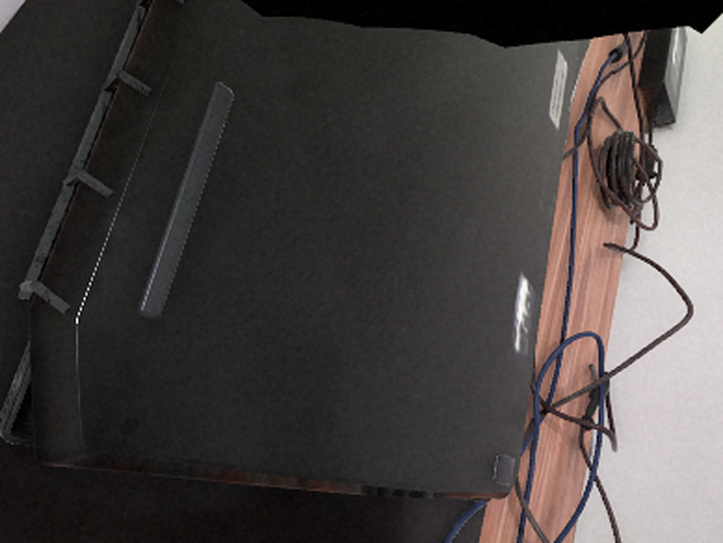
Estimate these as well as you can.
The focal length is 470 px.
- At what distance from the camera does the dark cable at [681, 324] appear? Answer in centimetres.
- By my estimate, the dark cable at [681, 324] is 36.0 centimeters from the camera.
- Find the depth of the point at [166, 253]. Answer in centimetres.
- The estimated depth of the point at [166, 253] from the camera is 11.8 centimeters.
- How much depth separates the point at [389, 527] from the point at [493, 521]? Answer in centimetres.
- From the viewpoint, the point at [493, 521] is farther than the point at [389, 527] by approximately 7.9 centimeters.
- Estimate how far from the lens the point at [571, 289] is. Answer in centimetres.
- Measured from the camera, the point at [571, 289] is 39.6 centimeters away.
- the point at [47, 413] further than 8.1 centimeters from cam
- Yes
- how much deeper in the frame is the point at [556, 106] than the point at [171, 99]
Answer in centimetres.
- The range offset of the point at [556, 106] beyond the point at [171, 99] is 19.6 centimeters.
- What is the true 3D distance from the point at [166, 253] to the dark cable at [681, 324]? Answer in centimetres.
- distance from the point at [166, 253] to the dark cable at [681, 324] is roughly 37.6 centimeters
